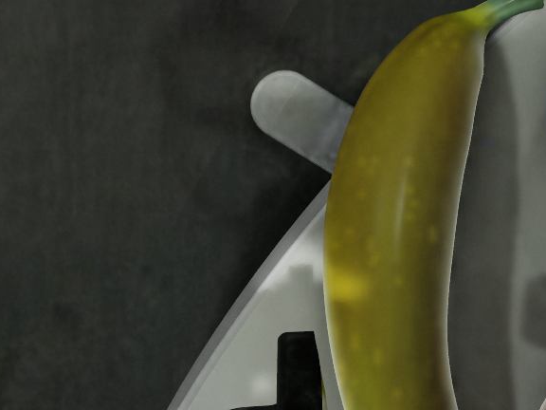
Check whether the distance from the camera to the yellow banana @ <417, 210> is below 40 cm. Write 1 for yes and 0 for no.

1

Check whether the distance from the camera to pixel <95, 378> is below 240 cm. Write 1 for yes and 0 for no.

1

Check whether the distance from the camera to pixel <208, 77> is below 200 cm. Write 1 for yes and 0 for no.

1

